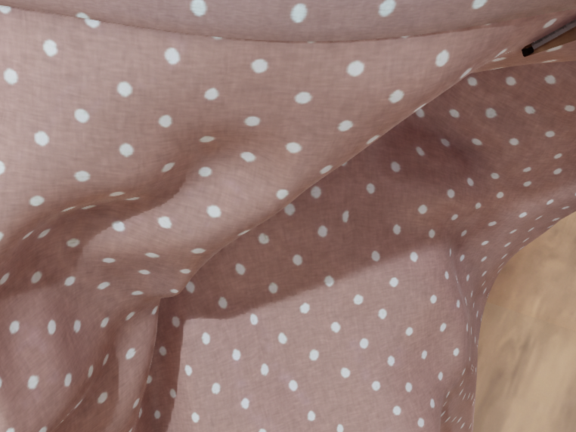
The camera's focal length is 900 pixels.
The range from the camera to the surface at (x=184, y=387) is 15.1 inches.
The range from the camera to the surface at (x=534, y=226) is 18.8 inches.
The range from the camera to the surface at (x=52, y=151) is 9.0 inches.
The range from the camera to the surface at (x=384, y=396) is 16.0 inches.
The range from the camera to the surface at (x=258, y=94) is 8.9 inches.
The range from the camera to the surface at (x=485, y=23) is 9.1 inches.
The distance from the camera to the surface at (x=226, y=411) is 15.2 inches.
